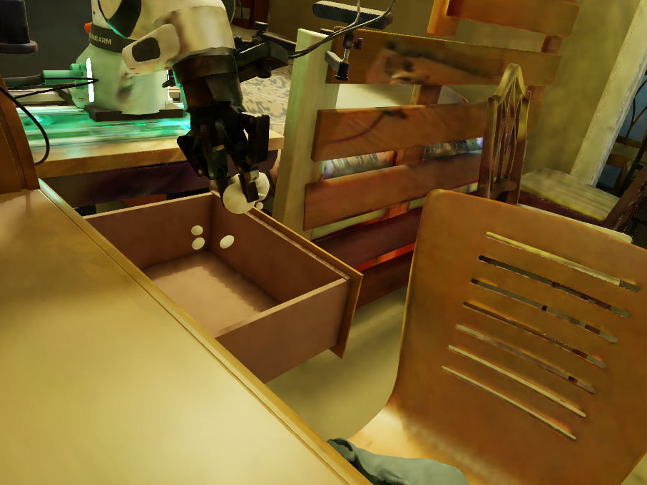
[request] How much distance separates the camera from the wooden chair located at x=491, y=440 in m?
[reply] about 0.824 m
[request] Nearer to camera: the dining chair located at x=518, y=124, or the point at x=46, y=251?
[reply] the point at x=46, y=251
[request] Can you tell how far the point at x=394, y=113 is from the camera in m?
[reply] about 1.527 m
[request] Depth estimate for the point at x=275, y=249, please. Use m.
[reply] about 0.784 m
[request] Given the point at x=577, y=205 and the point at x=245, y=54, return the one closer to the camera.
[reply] the point at x=245, y=54
